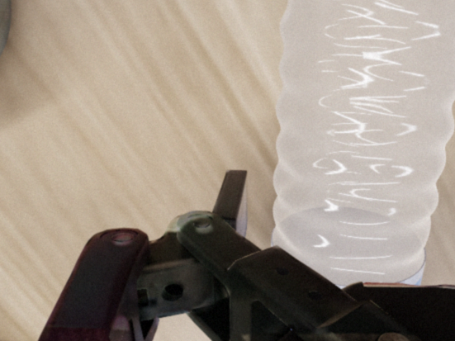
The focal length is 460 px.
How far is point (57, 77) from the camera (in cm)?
19.0
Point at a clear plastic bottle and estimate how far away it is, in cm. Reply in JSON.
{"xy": [368, 204], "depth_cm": 14.7}
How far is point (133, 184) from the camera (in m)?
0.21
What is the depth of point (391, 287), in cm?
10.1
